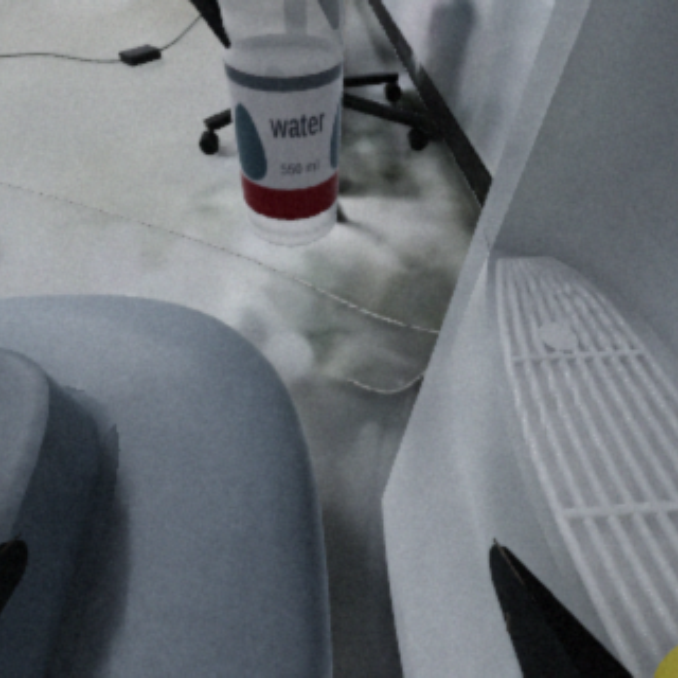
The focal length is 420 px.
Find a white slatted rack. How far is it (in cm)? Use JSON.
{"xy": [659, 545], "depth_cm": 11.7}
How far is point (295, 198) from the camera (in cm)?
24.9
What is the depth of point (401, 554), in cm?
40.6
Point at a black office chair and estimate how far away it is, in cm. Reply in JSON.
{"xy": [363, 104], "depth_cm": 108.2}
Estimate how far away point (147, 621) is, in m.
0.238
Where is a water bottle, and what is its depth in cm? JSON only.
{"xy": [278, 98], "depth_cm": 20.7}
